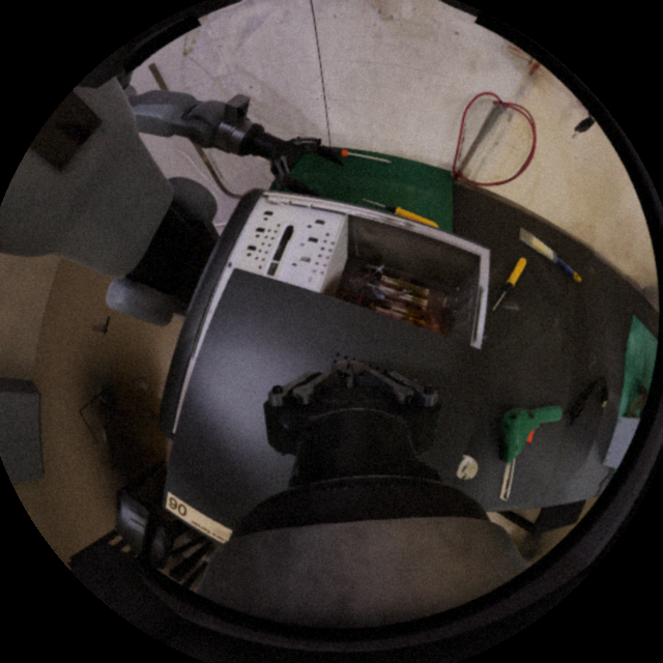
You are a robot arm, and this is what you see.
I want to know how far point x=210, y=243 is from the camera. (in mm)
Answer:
445 mm
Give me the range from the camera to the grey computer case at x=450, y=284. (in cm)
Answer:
41.0 cm
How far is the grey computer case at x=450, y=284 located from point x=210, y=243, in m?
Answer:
0.483 m
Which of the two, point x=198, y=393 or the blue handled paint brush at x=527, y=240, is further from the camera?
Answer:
the blue handled paint brush at x=527, y=240
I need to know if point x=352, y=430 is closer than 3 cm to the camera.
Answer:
no
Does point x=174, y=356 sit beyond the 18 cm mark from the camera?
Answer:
yes
